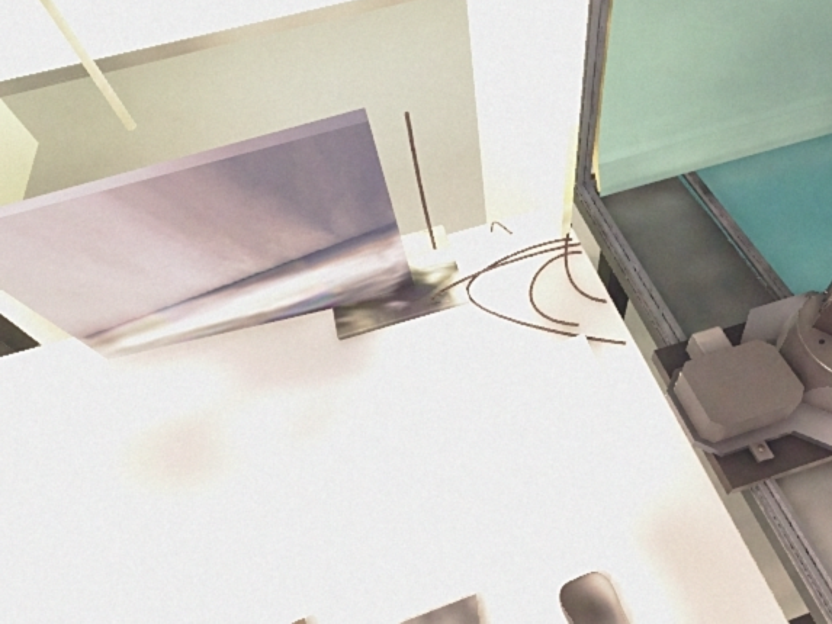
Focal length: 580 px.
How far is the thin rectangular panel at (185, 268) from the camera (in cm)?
70.1
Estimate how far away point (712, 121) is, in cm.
89.6
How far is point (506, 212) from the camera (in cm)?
131.0
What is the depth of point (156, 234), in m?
0.643
